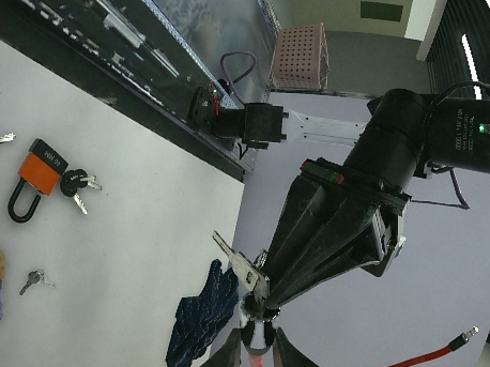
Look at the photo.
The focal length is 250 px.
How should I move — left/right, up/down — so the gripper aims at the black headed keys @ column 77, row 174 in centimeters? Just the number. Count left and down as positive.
(19.8, -13.6)

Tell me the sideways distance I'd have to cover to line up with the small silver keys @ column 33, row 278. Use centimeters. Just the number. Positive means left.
24.3

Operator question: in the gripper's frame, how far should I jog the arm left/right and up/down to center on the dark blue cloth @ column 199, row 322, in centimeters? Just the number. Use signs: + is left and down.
(12.8, 18.0)

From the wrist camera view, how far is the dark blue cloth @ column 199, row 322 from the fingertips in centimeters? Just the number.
44.7

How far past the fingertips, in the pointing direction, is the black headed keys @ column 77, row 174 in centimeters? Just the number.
5.4

